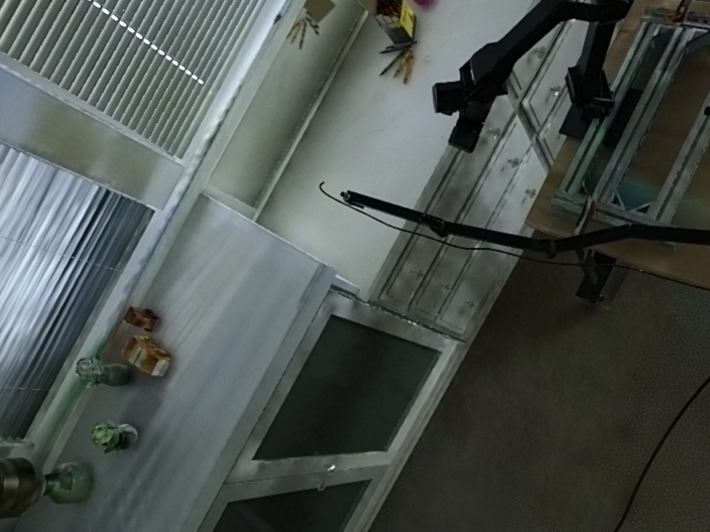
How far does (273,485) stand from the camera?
1494mm

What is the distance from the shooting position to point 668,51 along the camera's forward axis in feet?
3.917

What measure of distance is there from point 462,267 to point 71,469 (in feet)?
3.918

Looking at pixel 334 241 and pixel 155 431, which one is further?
pixel 334 241

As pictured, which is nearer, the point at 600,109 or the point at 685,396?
the point at 600,109

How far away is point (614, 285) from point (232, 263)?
132.4 cm

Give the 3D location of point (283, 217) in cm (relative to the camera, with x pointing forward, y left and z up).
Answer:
(159.7, 19.3, 13.4)

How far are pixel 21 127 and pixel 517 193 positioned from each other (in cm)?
138.0

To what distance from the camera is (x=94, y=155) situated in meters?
1.236

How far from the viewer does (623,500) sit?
171.8cm

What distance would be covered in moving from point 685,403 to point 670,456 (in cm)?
17.8

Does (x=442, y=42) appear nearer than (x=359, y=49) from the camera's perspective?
Yes

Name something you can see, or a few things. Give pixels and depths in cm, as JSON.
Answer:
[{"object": "drawer", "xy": [484, 207], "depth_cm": 170.6}, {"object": "oil lamp", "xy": [5, 480], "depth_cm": 123.2}, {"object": "crayon box", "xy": [402, 33], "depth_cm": 150.2}, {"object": "small plant ornament", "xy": [108, 435], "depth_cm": 130.9}]

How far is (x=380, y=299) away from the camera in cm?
150.7

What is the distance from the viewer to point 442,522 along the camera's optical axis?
199.4 centimetres

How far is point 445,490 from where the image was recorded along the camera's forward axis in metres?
2.019

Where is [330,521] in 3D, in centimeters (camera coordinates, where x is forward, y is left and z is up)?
(188.8, 8.2, -87.3)

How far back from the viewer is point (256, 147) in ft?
5.105
